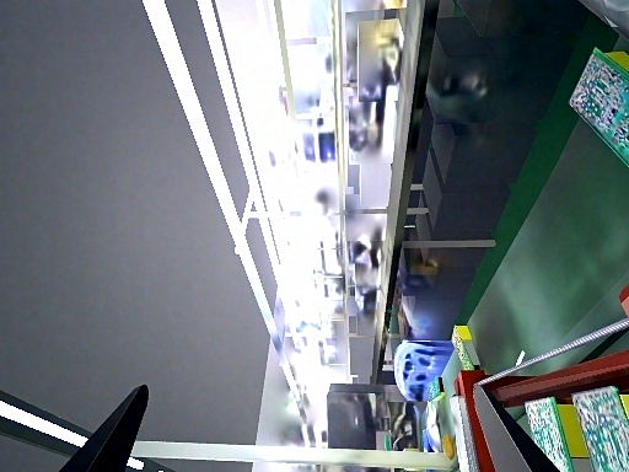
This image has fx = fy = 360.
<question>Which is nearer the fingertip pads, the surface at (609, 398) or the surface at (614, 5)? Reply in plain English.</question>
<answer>Of the surface at (609, 398) and the surface at (614, 5), the one closer to the gripper's fingertips is the surface at (609, 398).</answer>
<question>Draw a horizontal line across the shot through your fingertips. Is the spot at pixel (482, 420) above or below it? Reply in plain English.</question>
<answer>In the shot, the spot at pixel (482, 420) is below the fingertips.</answer>
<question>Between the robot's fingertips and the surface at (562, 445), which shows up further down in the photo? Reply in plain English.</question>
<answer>In the photo, the surface at (562, 445) appears further down.</answer>
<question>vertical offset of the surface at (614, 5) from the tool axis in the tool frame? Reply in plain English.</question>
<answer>The TCP, moving up or down in the gripper's own frame to center on the surface at (614, 5), needs to go 9.7 centimetres up.</answer>
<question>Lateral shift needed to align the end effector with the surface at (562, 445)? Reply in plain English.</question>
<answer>The lateral move that lines the hand up with the surface at (562, 445) is 25.8 centimetres right.</answer>
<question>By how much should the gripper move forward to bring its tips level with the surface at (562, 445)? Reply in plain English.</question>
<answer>The surface at (562, 445) lies ahead of the gripper tips, along the gripper axis, by 13.6 centimetres.</answer>
